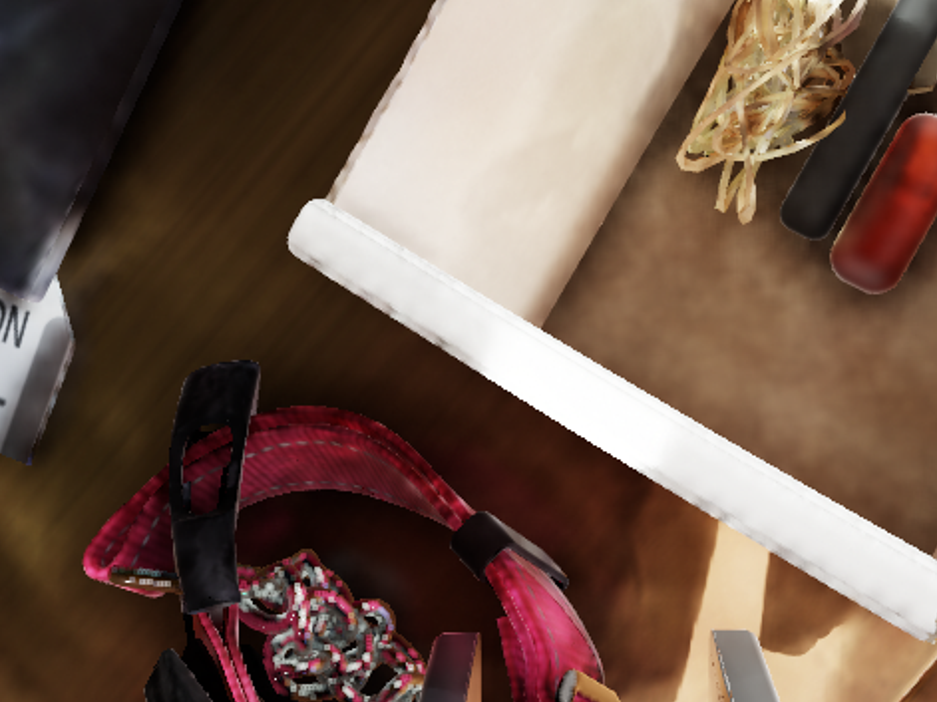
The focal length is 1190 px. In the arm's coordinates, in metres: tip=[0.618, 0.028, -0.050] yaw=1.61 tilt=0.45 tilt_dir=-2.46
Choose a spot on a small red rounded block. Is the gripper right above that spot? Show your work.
Small red rounded block: pixel (936, 162)
Going straight down, the gripper lands at: (608, 690)
Gap right in the image ≈ 0.053 m
Gap up in the image ≈ 0.081 m
Image right, in the arm's axes = (cos(yaw), sin(yaw)) = (cos(1.61), sin(1.61)) = (-0.039, 0.999)
Image up, in the arm's axes = (-sin(yaw), cos(yaw)) = (-0.999, -0.039)
Move = gap right × image right + gap up × image up = 0.053 × (-0.039, 0.999) + 0.081 × (-0.999, -0.039) = (-0.083, 0.050) m
New position = tip + move = (0.618, 0.028) + (-0.083, 0.050) = (0.535, 0.078) m
Length of the move = √((-0.083)² + 0.050²) = 0.097 m
Lined up (within 0.02 m)? 0.097 ≥ 0.02, so no
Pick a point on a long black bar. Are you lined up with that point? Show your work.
Long black bar: pixel (870, 126)
Going straight down, the gripper lands at: (608, 690)
Gap right in the image ≈ 0.044 m
Gap up in the image ≈ 0.089 m
Image right, in the arm's axes = (cos(yaw), sin(yaw)) = (cos(1.61), sin(1.61)) = (-0.039, 0.999)
Image up, in the arm's axes = (-sin(yaw), cos(yaw)) = (-0.999, -0.039)
Move = gap right × image right + gap up × image up = 0.044 × (-0.039, 0.999) + 0.089 × (-0.999, -0.039) = (-0.091, 0.040) m
New position = tip + move = (0.618, 0.028) + (-0.091, 0.040) = (0.527, 0.068) m
Length of the move = √((-0.091)² + 0.040²) = 0.099 m
Lined up (within 0.02 m)? 0.099 ≥ 0.02, so no
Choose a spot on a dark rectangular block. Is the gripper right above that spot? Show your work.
Dark rectangular block: pixel (6, 168)
Going straight down, the gripper lands at: (608, 690)
Gap right in the image ≈ -0.131 m
Gap up in the image ≈ 0.099 m
Image right, in the arm's axes = (cos(yaw), sin(yaw)) = (cos(1.61), sin(1.61)) = (-0.039, 0.999)
Image up, in the arm's axes = (-sin(yaw), cos(yaw)) = (-0.999, -0.039)
Move = gap right × image right + gap up × image up = -0.131 × (-0.039, 0.999) + 0.099 × (-0.999, -0.039) = (-0.094, -0.135) m
New position = tip + move = (0.618, 0.028) + (-0.094, -0.135) = (0.524, -0.107) m
Length of the move = √((-0.094)² + (-0.135)²) = 0.165 m
Lined up (within 0.02 m)? 0.165 ≥ 0.02, so no
